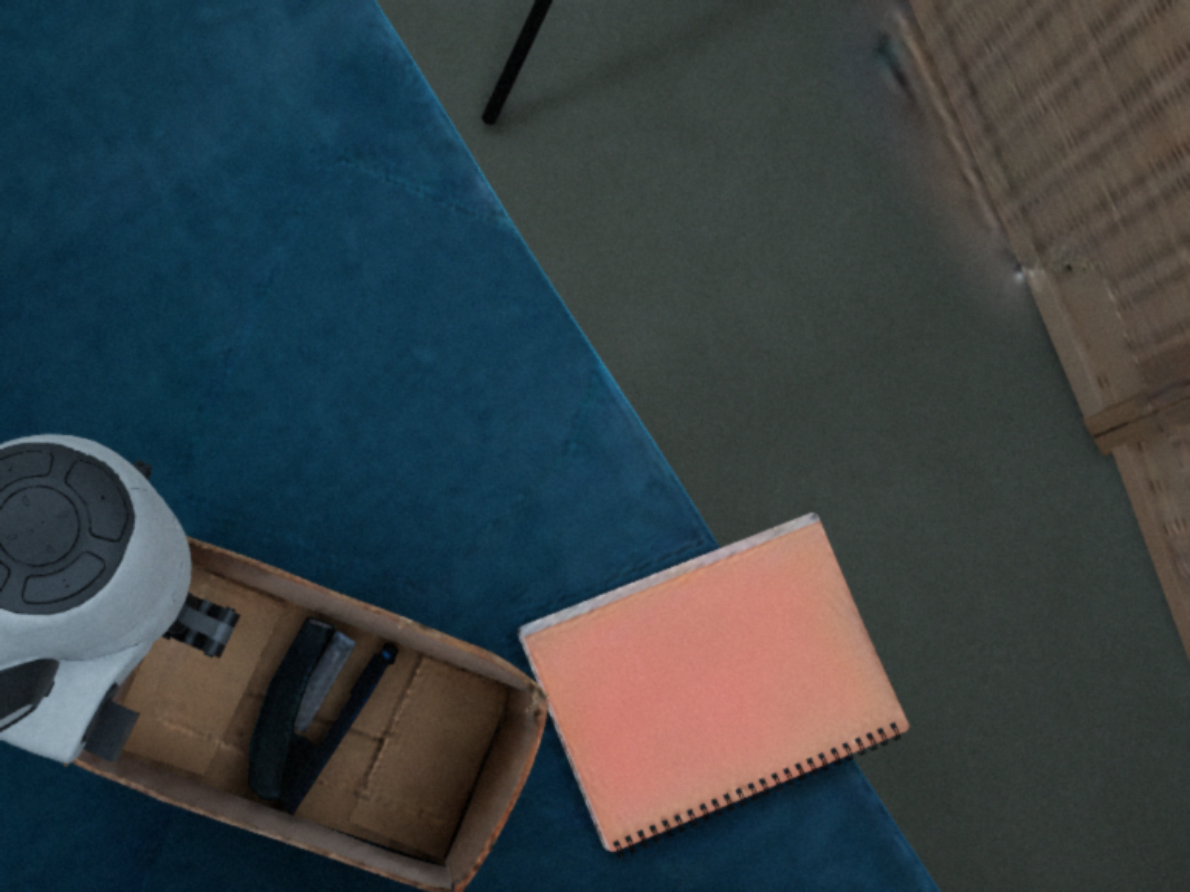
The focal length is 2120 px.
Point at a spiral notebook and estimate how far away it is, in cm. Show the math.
Position in the image: (691, 702)
Opposite edges: (562, 746), (862, 623)
Size in the image = sqrt((862 - 562)**2 + (746 - 623)**2) = 324 px
Actual size ~ 20.4 cm
Distance = focal length * actual size / size in the image = 2120 * 20.4 / 324 = 133.5 cm
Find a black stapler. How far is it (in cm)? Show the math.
Position in the image: (296, 702)
Opposite edges: (260, 799), (351, 638)
Size in the image = sqrt((351 - 260)**2 + (799 - 638)**2) = 185 px
Actual size ~ 10.8 cm
Distance = focal length * actual size / size in the image = 2120 * 10.8 / 185 = 123.8 cm
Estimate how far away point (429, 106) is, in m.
1.350
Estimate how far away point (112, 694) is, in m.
0.973
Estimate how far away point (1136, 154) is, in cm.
181.6
